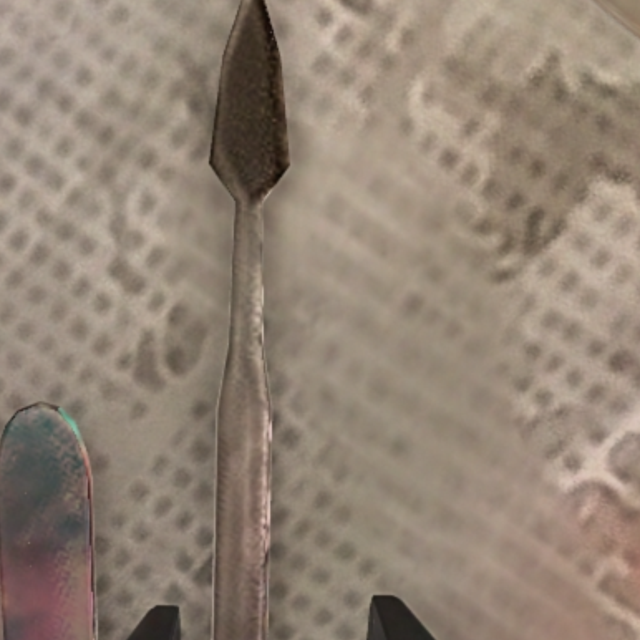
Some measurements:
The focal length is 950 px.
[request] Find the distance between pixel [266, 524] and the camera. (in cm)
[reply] Around 11.6 cm
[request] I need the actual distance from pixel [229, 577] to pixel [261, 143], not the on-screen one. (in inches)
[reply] Around 2.1 in
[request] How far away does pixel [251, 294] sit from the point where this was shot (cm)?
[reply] Around 11.2 cm
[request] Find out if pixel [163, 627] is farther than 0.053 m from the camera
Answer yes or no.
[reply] Yes
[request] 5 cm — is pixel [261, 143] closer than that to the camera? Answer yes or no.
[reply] No
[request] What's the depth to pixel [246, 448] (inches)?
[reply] Around 4.5 in
